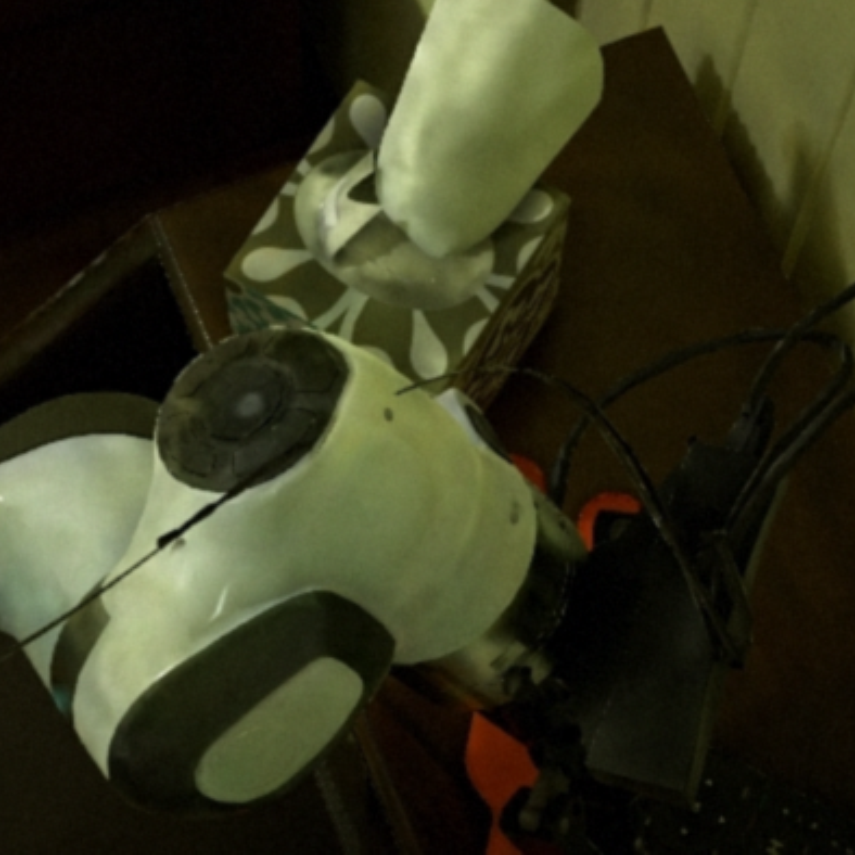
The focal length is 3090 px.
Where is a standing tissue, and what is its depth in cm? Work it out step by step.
Location: (474, 90)
Edges: (390, 218), (546, 0)
Size in the image = √((546 − 390)² + (218 − 0)²) = 268 px
Physical size ≈ 11.6 cm
Depth = focal length × physical size / size in the image = 3090 × 11.6 / 268 = 133.7 cm
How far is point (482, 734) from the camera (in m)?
1.393
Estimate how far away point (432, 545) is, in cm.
108.5
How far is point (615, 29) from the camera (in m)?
1.697
